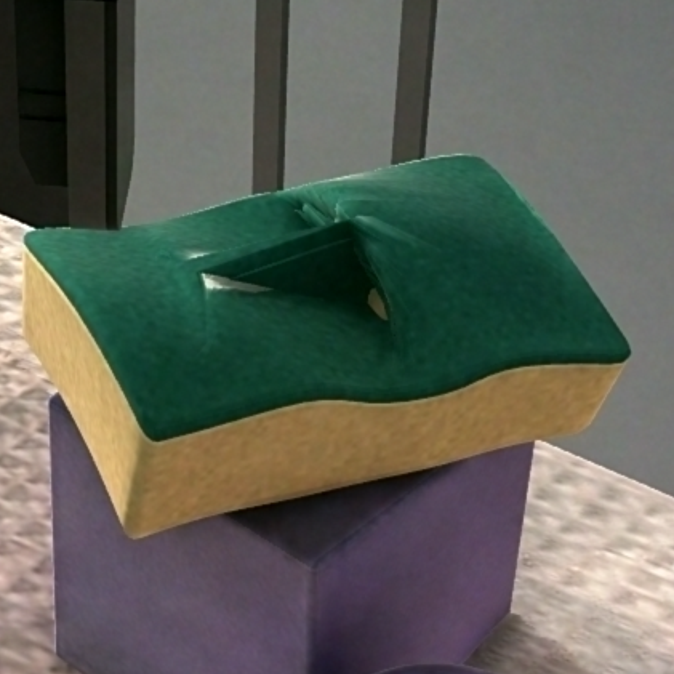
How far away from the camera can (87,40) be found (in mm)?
254

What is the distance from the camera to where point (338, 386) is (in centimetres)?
34.4

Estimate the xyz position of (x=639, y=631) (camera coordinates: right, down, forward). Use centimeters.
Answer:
(6.5, 6.4, 42.9)

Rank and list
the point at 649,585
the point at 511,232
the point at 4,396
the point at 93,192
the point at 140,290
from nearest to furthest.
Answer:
the point at 93,192, the point at 140,290, the point at 511,232, the point at 649,585, the point at 4,396

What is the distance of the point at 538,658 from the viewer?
422 millimetres

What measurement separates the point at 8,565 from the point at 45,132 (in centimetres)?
18.9

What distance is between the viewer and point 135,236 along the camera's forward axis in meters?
0.372

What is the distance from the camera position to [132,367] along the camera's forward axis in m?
0.333

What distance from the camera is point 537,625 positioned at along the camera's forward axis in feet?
1.408

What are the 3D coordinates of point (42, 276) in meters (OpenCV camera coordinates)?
(-0.053, -0.011, 0.359)

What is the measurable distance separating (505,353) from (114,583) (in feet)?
0.305

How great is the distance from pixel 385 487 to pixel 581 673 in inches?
3.23

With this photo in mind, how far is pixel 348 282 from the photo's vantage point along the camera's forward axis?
0.368m

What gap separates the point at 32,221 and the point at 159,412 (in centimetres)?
52.8

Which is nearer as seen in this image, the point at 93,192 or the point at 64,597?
the point at 93,192

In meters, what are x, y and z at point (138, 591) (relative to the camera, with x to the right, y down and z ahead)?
(-0.038, 0.049, 0.386)

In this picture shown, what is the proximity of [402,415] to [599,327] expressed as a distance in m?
0.042

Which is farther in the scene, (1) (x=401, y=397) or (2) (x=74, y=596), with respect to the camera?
(2) (x=74, y=596)

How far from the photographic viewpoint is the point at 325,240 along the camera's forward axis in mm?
363

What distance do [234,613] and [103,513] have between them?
0.110ft

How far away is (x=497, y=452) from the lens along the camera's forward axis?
38.5 cm

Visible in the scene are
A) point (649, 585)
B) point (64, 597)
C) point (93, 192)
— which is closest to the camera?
point (93, 192)

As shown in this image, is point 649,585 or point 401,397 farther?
point 649,585
